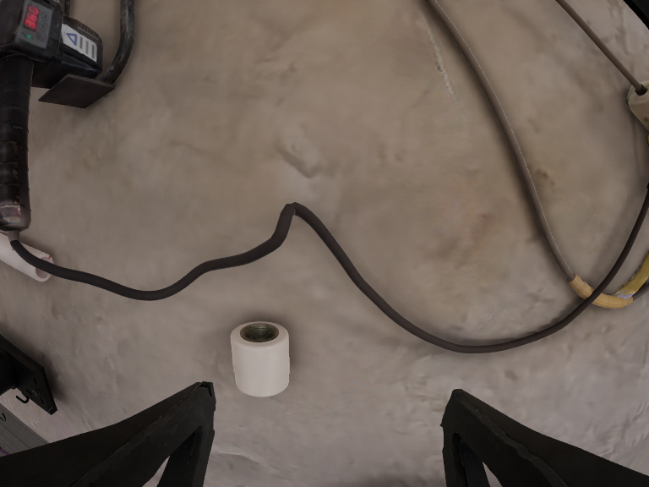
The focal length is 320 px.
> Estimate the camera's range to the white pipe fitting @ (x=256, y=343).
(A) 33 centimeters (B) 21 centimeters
(B)
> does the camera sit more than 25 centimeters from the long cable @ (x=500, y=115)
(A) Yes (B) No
(B)
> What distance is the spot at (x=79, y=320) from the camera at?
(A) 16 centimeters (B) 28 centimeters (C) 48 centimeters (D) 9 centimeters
(B)
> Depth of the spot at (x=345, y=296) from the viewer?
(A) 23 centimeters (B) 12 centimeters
(A)
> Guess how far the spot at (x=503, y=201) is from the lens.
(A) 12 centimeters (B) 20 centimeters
(B)
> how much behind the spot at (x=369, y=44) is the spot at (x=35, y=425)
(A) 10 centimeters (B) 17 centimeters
(B)
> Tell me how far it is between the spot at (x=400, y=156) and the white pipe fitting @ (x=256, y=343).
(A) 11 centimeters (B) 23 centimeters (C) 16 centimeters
(C)
